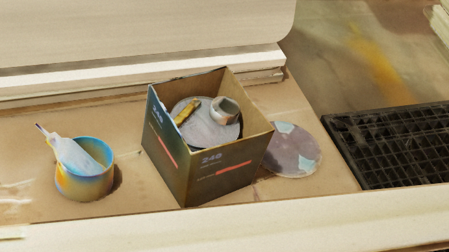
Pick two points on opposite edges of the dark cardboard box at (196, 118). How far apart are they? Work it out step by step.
Real span ≈ 18.6 cm
Edges: (171, 79), (240, 188)
Span in pixels = sqrt((240 - 171)^2 + (188 - 79)^2) = 129 px
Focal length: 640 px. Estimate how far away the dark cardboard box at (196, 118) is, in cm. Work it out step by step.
Distance from the camera = focal length * real span / span in pixels = 640 * 18.6 / 129 = 92.3 cm
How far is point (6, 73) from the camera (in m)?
0.89
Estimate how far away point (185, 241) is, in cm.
77.8
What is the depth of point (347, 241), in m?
0.86
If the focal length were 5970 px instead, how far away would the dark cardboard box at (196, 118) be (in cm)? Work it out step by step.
Distance from the camera = focal length * real span / span in pixels = 5970 * 18.6 / 129 = 860.8 cm
